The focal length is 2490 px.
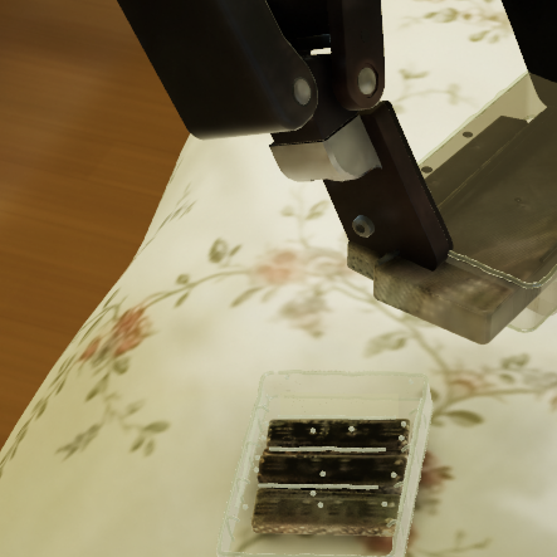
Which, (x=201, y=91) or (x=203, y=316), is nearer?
(x=201, y=91)

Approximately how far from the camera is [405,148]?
502 mm

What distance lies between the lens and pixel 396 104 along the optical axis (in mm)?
769

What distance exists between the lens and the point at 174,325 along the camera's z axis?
27.57 inches

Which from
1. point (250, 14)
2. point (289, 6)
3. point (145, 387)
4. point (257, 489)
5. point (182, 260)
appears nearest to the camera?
point (250, 14)

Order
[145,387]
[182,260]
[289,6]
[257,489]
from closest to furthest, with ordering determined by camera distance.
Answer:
[289,6]
[257,489]
[145,387]
[182,260]

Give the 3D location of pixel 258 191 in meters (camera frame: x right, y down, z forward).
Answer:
(-0.006, -0.026, 0.747)

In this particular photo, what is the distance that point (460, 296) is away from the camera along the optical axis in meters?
0.50

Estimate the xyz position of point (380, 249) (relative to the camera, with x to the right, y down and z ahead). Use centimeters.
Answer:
(2.1, -0.6, 51.6)

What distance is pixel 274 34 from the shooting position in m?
0.47

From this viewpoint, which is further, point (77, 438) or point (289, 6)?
point (77, 438)

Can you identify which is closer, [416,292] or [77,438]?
[416,292]

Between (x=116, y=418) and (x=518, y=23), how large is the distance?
184 mm

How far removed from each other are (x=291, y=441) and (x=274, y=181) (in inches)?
5.20

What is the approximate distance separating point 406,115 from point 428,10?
0.06 m

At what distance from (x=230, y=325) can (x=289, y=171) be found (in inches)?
7.61

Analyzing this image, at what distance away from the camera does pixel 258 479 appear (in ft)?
2.07

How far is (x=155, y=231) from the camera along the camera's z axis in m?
0.79

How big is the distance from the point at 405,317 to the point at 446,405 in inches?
1.54

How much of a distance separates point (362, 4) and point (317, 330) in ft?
0.67

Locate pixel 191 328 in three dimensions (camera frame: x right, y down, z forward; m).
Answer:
(-0.024, 0.014, 0.695)

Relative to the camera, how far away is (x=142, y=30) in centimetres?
48.0

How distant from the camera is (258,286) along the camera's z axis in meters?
0.70
